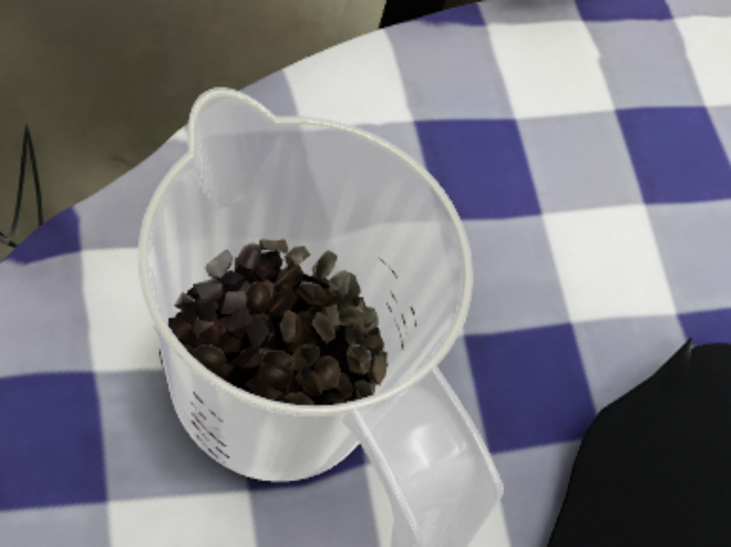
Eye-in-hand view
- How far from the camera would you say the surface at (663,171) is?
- 406 mm
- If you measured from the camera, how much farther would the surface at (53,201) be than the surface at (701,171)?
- 779 mm
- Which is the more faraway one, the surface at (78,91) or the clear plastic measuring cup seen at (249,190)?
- the surface at (78,91)
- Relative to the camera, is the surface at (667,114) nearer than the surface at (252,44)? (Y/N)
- Y
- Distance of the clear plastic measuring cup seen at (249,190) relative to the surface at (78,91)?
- 1030 mm
